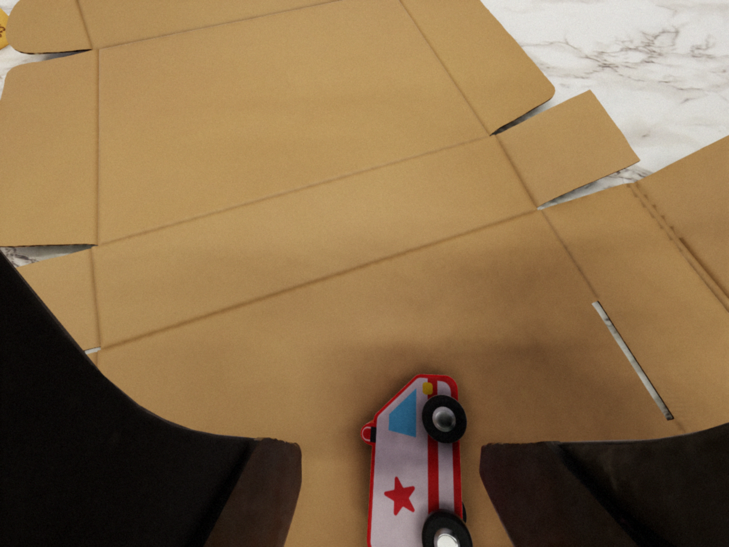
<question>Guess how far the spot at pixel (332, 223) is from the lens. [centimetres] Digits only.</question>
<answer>16.2</answer>
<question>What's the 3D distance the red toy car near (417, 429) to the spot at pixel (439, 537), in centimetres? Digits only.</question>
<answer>3.1</answer>
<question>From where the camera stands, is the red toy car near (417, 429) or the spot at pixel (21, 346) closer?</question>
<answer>spot at pixel (21, 346)</answer>
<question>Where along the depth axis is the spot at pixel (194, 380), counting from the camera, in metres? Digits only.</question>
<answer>0.136</answer>
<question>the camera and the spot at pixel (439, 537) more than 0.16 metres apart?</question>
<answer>no</answer>
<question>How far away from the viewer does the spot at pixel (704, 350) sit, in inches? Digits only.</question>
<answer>5.4</answer>
